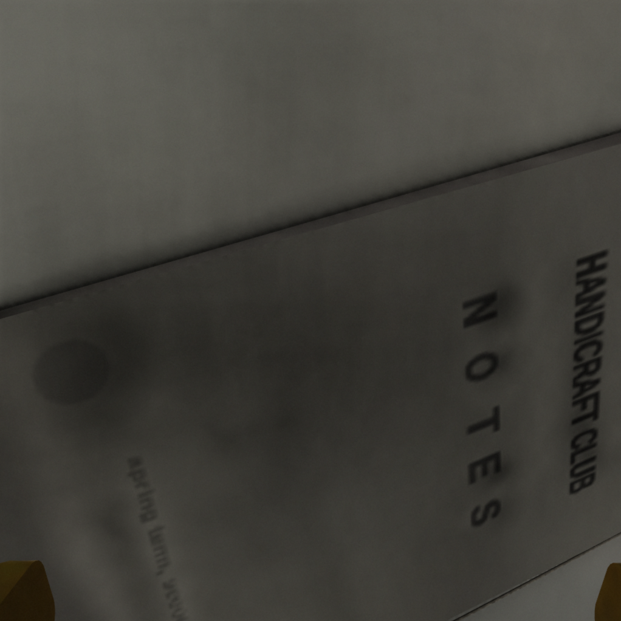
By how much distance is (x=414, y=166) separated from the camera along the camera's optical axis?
213 mm

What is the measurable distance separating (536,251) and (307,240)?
0.08 metres

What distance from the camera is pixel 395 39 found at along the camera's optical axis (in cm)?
19.6

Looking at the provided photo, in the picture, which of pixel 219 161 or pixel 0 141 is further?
pixel 219 161

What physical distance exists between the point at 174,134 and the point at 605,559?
0.28m

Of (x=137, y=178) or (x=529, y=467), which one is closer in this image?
(x=137, y=178)

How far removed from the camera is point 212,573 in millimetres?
225

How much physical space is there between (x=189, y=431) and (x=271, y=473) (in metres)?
0.03

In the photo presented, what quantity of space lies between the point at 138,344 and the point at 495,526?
0.519 feet

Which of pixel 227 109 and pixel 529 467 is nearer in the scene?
pixel 227 109

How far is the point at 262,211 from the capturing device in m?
0.20

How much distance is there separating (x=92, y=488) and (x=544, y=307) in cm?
15.0

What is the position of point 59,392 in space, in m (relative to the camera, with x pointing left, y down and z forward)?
(0.062, 0.020, 0.182)

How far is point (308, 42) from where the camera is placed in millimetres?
186

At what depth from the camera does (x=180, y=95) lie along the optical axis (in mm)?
177

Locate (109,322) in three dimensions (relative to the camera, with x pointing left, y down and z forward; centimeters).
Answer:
(5.0, 0.3, 18.0)

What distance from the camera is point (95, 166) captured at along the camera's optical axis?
0.17m

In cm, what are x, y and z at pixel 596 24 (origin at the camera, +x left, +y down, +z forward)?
(-8.7, -8.7, 22.2)

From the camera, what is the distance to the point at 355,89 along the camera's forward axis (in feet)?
0.64

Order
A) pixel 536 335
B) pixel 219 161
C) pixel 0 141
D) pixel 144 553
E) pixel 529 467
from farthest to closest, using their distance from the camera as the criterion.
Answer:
pixel 529 467, pixel 536 335, pixel 144 553, pixel 219 161, pixel 0 141

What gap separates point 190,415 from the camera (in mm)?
200

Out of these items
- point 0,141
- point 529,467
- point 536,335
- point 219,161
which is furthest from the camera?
point 529,467
